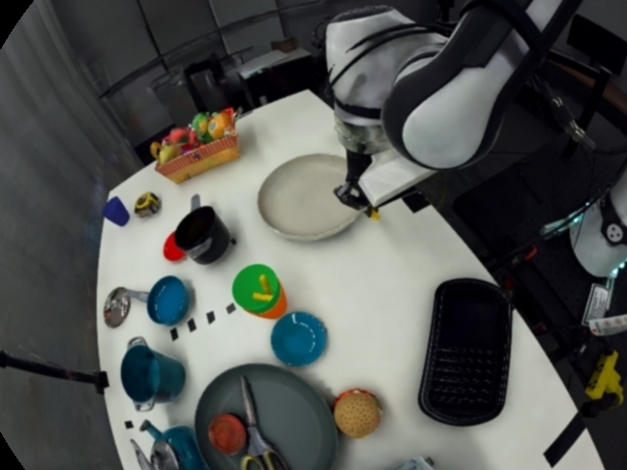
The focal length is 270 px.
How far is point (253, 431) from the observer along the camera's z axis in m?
0.35

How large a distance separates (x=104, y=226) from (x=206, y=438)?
782 mm

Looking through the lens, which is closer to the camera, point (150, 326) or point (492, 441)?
point (492, 441)

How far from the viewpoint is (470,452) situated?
0.27m

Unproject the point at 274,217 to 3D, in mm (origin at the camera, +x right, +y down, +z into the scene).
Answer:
(-89, -41, 598)

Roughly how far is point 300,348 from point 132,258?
54.7cm

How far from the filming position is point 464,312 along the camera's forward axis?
15.95 inches

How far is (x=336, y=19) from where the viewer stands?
0.20 m

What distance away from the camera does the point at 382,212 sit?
559 millimetres

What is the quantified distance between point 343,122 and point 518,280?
1.453 feet

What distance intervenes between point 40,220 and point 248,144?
0.93 meters

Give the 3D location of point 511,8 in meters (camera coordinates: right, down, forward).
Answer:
(0.113, -0.138, 0.083)

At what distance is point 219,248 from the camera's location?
0.53 metres

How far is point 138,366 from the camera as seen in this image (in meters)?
0.42

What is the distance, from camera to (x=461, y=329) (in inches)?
15.40

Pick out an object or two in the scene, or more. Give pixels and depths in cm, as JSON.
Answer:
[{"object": "black baking tray", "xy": [467, 354], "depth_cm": 36.4}, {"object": "hamburger toy", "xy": [362, 418], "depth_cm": 30.0}, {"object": "scissors", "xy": [256, 446], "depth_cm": 33.3}, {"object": "teal pot", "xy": [143, 382], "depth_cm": 41.9}]

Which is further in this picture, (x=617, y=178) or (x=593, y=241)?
(x=617, y=178)

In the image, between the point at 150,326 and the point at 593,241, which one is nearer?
the point at 593,241
